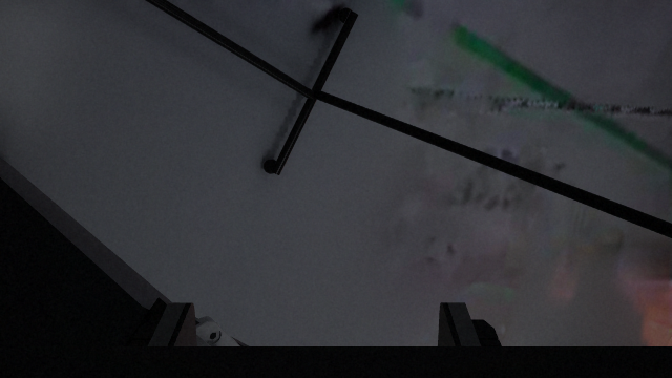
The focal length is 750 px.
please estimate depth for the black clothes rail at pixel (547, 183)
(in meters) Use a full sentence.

The black clothes rail at pixel (547, 183) sits 1.25 metres from the camera.

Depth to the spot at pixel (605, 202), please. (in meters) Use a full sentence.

The z-distance from the camera to the spot at pixel (605, 202) is 1.17 metres.

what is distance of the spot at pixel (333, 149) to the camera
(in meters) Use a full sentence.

The estimated depth of the spot at pixel (333, 149) from the camera is 1.84 metres.

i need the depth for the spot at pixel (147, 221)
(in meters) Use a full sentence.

The spot at pixel (147, 221) has a depth from the camera of 1.55 metres.

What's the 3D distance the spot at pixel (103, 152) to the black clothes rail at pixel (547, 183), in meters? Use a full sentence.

Between the spot at pixel (103, 152) and the black clothes rail at pixel (547, 183), the distance is 0.82 metres.

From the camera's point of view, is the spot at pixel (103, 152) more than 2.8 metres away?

Nope.

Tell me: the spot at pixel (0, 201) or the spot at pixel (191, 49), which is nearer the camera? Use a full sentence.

Comparing how far the spot at pixel (0, 201) and the spot at pixel (191, 49) are from the camera, the nearer is the spot at pixel (0, 201).

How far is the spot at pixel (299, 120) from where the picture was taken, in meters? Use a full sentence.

From the look of it, the spot at pixel (299, 120) is 1.67 metres from the camera.

